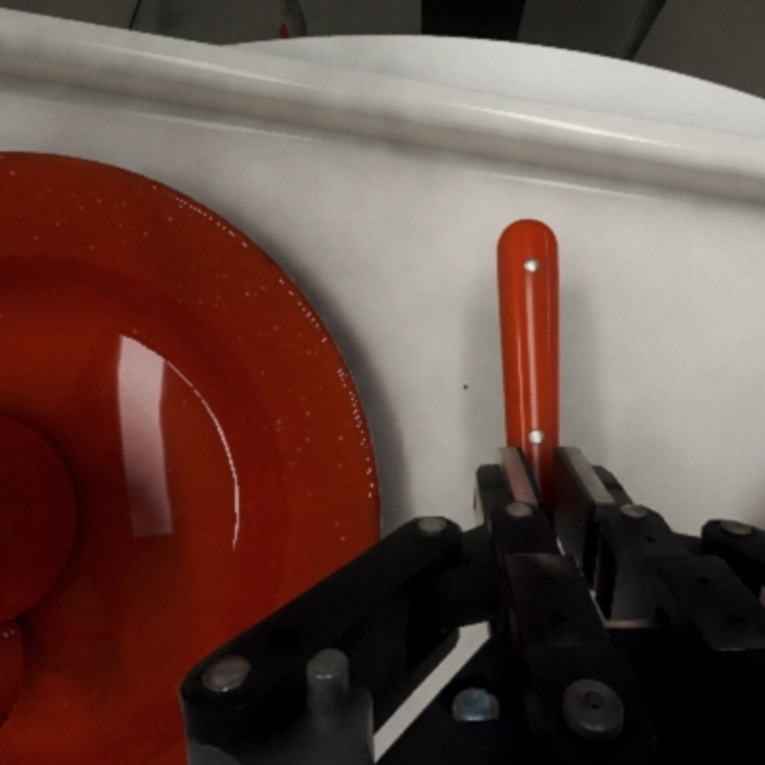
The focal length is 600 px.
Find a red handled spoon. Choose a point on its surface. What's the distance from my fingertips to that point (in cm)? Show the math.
Where the fingertips would meet: pixel (533, 481), depth ≈ 16.9 cm
Red handled spoon: pixel (540, 375), depth ≈ 16.8 cm
Forward = object depth − fingertip depth = 16.8 − 16.9 = -0.1 cm
Right of the fingertips ≈ 0.2 cm
Down from the fingertips ≈ -3.0 cm
Distance = √(forward² + right² + down²) = √((-0.1)² + 0.2² + (-3.0)²) = 3.0 cm
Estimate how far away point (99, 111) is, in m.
0.232
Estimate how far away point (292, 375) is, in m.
0.207
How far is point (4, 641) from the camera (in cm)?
20.3
